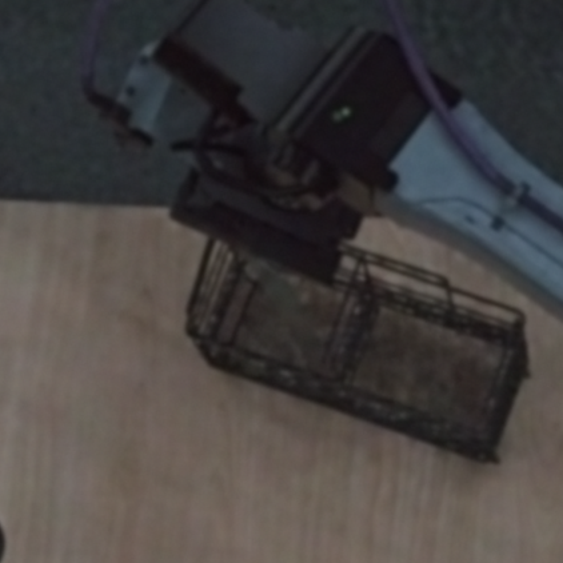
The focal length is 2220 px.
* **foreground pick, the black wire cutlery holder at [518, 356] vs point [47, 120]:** the black wire cutlery holder at [518, 356]
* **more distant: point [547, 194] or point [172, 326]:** point [172, 326]
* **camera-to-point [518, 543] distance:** 1.5 metres
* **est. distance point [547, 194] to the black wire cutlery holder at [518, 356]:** 0.4 metres
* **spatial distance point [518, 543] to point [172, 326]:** 0.3 metres
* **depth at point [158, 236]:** 1.6 metres
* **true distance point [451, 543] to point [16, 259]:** 0.4 metres
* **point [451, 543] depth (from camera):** 1.5 metres
